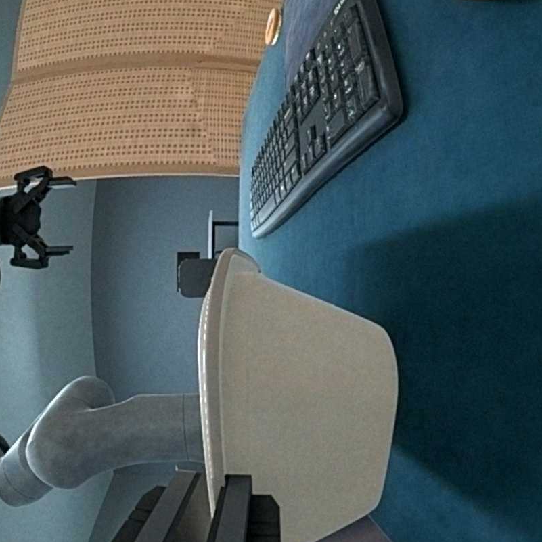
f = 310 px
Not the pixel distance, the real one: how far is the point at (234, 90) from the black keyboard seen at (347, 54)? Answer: It comes to 97.6 cm.
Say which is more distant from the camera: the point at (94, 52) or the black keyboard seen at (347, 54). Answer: The point at (94, 52) is farther.
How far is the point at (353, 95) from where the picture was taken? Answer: Its depth is about 18.2 cm.
